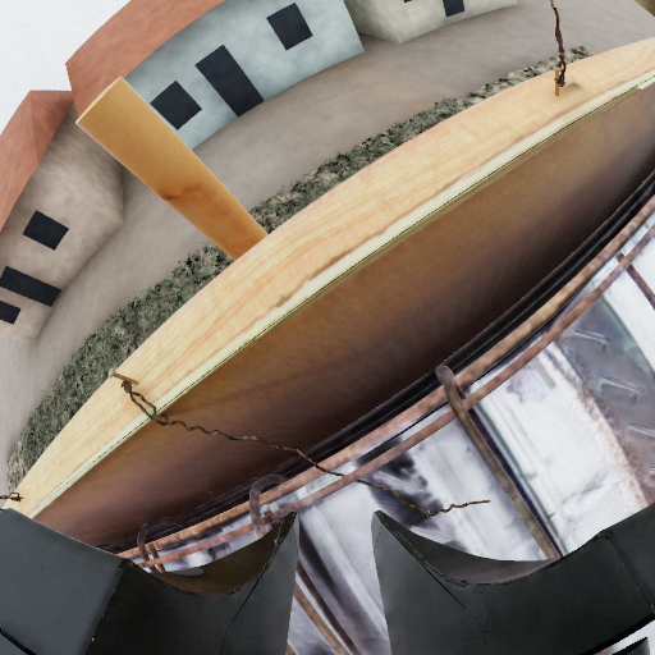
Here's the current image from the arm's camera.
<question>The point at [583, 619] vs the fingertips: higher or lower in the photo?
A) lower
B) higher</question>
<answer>A)</answer>
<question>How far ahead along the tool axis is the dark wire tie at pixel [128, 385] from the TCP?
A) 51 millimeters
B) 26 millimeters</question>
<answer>A)</answer>
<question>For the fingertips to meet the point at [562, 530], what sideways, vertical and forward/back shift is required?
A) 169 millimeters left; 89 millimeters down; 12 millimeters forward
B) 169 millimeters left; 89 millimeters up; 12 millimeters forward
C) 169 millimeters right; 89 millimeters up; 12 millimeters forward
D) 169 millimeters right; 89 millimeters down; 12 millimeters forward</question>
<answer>D)</answer>
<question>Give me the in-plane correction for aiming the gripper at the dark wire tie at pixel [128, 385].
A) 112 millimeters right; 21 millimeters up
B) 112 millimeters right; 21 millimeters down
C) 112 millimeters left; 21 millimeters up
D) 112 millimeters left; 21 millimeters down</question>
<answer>C)</answer>
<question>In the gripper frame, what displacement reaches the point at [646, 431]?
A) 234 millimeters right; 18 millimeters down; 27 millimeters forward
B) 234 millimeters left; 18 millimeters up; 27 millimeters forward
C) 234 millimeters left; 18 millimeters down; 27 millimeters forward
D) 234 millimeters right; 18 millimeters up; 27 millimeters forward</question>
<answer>A)</answer>
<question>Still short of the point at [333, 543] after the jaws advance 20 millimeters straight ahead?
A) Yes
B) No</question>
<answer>A)</answer>
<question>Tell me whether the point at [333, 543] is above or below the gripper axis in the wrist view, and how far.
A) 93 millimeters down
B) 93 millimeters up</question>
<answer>A)</answer>
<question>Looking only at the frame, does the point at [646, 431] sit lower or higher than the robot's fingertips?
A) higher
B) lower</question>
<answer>A)</answer>
